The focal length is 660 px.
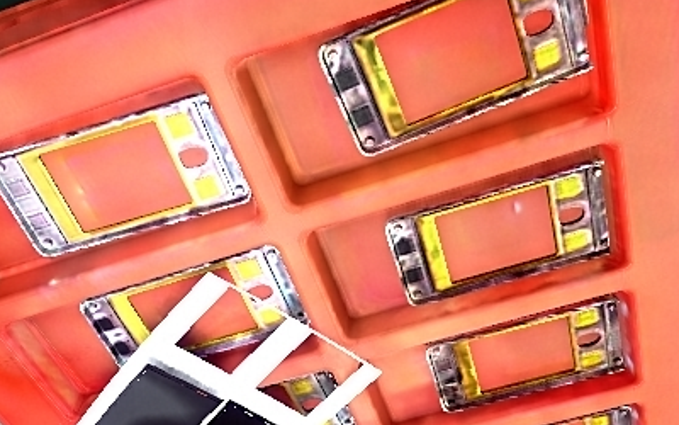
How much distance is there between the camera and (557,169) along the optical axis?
0.897ft

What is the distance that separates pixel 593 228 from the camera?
28.8 cm

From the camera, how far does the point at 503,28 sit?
0.244 metres

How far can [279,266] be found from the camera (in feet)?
0.950

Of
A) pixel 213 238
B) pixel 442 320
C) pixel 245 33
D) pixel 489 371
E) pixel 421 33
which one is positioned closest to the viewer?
pixel 245 33

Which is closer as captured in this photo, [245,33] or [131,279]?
[245,33]

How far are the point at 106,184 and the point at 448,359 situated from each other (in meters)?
0.180

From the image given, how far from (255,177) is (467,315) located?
116 mm

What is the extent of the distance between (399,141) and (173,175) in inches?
3.60

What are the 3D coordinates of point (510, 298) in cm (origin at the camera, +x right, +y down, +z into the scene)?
(7.6, 3.8, 29.3)

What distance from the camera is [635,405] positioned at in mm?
339

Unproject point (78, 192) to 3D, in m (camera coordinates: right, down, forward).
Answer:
(-0.106, -0.008, 0.267)

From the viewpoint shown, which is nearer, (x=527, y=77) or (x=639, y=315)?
(x=527, y=77)

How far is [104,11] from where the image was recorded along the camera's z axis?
8.54 inches

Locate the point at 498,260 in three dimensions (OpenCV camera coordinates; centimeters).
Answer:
(7.2, 2.2, 29.9)

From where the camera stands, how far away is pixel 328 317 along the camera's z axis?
29.0 cm

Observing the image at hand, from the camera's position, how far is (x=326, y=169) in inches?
10.56

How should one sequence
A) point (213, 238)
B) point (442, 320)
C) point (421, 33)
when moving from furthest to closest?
point (442, 320), point (213, 238), point (421, 33)

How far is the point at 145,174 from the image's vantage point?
10.40 inches

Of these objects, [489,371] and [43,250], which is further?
[489,371]

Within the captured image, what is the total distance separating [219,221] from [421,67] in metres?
0.101

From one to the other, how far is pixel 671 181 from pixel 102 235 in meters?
0.233

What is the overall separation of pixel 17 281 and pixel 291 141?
133 millimetres
